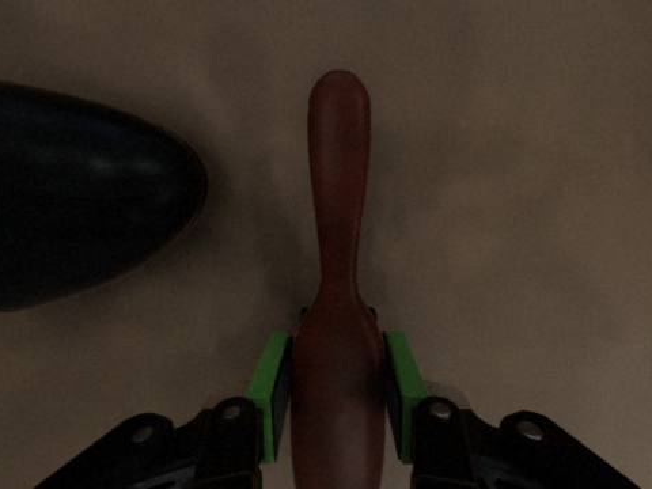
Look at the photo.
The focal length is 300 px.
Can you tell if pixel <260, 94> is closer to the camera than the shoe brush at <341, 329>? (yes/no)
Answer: No.
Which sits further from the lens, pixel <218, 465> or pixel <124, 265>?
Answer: Pixel <124, 265>.
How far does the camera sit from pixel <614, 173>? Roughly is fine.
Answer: 0.12 m.
